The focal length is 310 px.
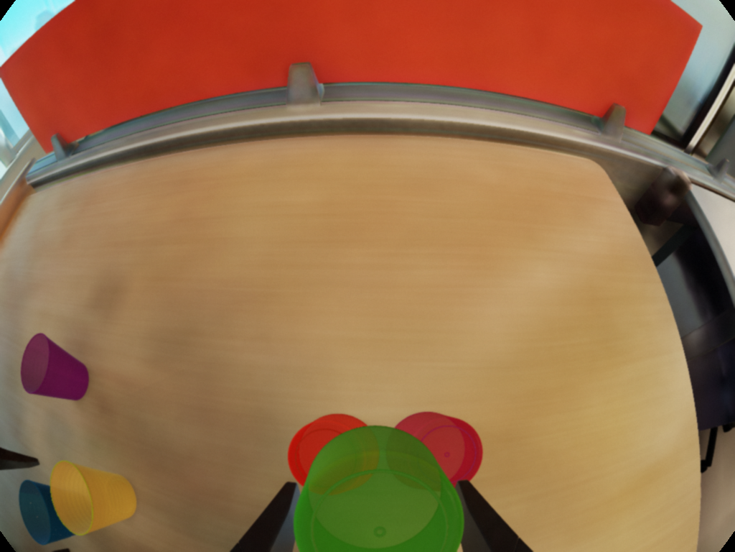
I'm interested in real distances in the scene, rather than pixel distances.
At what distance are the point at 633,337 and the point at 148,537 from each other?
633mm

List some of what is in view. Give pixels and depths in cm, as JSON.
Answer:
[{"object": "purple plastic cup", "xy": [68, 383], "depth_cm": 23.0}, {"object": "yellow plastic cup", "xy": [112, 498], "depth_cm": 16.9}]

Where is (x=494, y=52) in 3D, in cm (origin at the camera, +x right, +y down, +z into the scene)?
(20.5, -36.0, 37.8)

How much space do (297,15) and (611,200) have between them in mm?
605

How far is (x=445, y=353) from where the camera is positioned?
0.984ft

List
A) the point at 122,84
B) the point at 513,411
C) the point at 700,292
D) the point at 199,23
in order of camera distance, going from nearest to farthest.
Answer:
1. the point at 513,411
2. the point at 199,23
3. the point at 122,84
4. the point at 700,292

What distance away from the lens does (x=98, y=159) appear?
19.88 inches

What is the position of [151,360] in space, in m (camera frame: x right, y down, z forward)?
(-0.256, 0.100, 0.293)

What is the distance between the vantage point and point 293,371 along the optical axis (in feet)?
0.960

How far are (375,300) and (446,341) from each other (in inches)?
3.40

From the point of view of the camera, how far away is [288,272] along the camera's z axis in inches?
13.79

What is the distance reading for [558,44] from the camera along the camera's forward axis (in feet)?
1.101

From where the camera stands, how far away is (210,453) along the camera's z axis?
246 mm

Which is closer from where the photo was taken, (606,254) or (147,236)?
(606,254)

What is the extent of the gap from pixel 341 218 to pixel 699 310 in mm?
1116

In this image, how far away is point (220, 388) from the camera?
281 mm

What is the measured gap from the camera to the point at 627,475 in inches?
8.26

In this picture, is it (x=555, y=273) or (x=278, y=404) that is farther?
(x=555, y=273)
